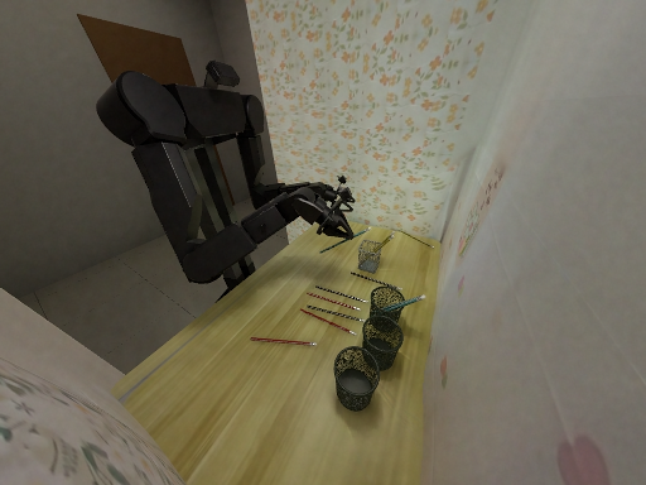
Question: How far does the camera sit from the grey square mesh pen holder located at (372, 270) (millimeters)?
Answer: 711 mm

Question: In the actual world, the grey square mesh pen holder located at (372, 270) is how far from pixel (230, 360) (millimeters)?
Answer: 517 mm

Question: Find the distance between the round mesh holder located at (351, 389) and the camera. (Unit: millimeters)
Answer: 419 mm

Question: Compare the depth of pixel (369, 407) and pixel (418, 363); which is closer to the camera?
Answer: pixel (369, 407)

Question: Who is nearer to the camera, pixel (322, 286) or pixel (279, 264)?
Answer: pixel (322, 286)

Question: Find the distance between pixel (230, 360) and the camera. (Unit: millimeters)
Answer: 484 mm

